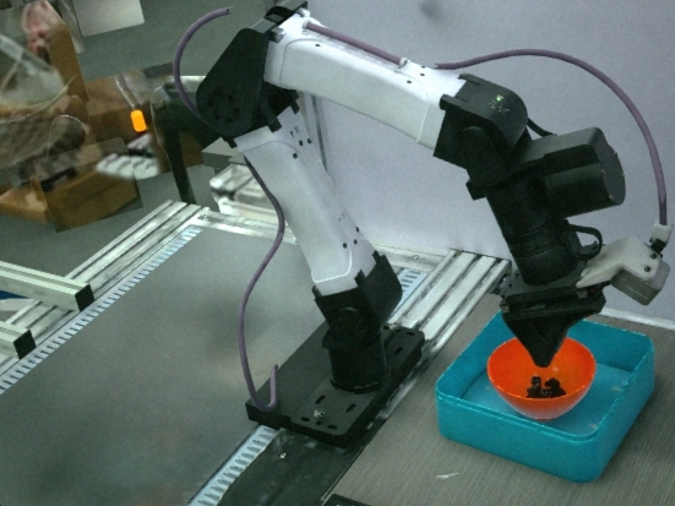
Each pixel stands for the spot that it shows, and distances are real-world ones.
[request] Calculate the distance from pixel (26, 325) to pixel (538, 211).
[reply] Pixel (26, 325) and pixel (538, 211) are 79.4 centimetres apart.
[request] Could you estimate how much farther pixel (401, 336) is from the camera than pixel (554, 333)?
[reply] Measured from the camera, pixel (401, 336) sits behind pixel (554, 333) by 22.0 centimetres.
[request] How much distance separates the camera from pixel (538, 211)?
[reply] The camera sees pixel (538, 211) at a depth of 93.7 centimetres.
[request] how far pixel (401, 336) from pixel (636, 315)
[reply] Straight-line distance, pixel (401, 336) to pixel (636, 315): 31.4 centimetres.
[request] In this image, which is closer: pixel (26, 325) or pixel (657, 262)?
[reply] In the comparison between pixel (26, 325) and pixel (657, 262), the closer to the camera is pixel (657, 262).
